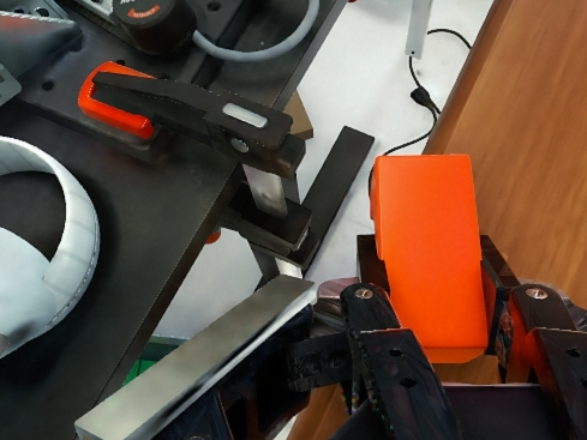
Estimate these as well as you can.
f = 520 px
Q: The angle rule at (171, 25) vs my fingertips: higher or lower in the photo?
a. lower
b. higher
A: b.
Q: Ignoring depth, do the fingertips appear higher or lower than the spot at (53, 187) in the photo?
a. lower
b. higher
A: a.
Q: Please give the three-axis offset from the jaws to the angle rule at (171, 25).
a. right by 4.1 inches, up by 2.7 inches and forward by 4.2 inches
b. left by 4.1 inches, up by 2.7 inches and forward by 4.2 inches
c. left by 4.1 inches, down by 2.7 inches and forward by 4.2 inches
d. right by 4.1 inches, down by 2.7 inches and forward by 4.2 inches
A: b.
